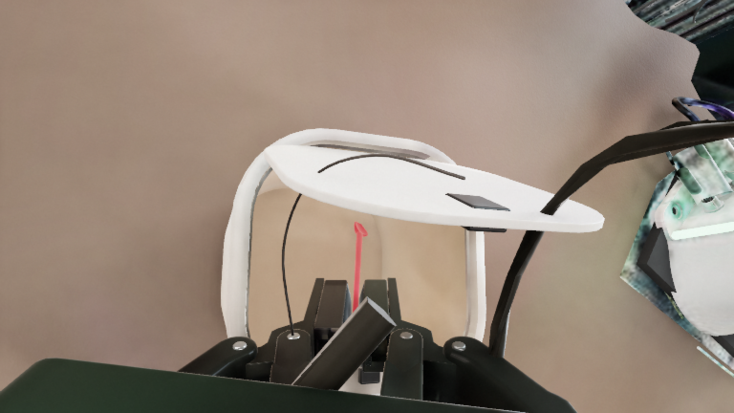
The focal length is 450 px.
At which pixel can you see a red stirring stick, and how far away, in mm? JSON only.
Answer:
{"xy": [358, 229], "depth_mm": 317}

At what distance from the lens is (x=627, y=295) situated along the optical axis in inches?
17.51

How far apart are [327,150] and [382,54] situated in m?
0.205

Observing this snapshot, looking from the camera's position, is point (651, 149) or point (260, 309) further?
point (260, 309)

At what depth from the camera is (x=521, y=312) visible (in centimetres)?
39.5

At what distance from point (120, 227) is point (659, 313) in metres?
0.497

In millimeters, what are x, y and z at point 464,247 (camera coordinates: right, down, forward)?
(55, 23, 252)

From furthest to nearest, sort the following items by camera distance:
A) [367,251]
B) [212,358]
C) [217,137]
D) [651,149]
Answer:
[367,251]
[217,137]
[212,358]
[651,149]

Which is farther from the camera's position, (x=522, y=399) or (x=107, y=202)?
(x=107, y=202)

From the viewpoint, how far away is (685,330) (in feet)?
1.530

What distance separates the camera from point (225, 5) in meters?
0.337

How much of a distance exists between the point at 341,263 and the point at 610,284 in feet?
0.914

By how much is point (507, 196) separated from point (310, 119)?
221 mm

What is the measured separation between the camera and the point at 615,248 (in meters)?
0.448

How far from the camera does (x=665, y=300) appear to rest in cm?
46.1

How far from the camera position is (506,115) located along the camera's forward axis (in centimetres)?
42.1

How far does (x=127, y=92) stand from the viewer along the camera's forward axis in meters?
0.304

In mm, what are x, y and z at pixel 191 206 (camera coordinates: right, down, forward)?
(-120, 0, 308)
